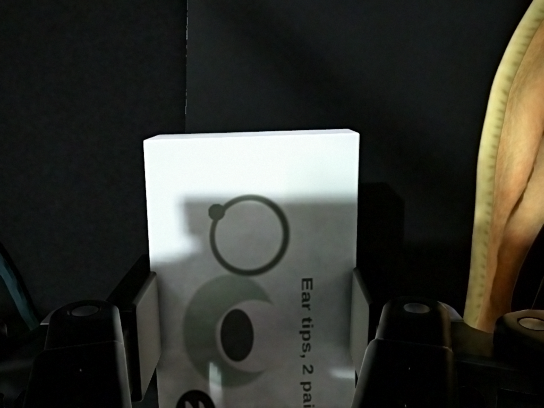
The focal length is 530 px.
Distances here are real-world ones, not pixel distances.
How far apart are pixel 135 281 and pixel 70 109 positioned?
0.347 ft

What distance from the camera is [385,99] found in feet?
0.588

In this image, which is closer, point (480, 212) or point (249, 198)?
point (249, 198)

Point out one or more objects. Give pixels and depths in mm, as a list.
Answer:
- blue cable (25, 309): 212 mm

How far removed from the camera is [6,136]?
0.657 feet

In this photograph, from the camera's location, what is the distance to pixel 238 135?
0.400 feet

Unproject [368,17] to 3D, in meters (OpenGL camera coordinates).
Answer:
(0.032, 0.061, -0.174)

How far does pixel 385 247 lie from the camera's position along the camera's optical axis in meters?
0.191

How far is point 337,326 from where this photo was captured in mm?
129

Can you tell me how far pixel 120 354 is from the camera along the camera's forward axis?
72 millimetres

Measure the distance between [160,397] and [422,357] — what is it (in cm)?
8.2

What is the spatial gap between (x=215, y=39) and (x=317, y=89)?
3.7 centimetres

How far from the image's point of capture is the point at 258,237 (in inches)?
4.85

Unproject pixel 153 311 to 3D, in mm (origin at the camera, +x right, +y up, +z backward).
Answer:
(-27, -24, -121)

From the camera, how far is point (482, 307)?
0.161 m

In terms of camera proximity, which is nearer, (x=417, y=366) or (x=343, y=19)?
(x=417, y=366)

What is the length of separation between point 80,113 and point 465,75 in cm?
13.8

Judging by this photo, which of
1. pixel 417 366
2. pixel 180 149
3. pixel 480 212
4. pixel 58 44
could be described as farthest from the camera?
pixel 58 44
